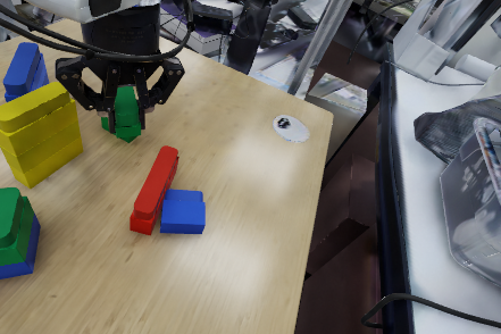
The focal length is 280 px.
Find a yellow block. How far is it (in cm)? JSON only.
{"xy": [39, 113], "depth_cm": 36.6}
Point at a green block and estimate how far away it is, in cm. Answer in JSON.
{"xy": [0, 245], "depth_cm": 28.7}
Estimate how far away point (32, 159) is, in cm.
39.2
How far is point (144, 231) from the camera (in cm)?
40.7
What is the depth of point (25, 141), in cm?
36.7
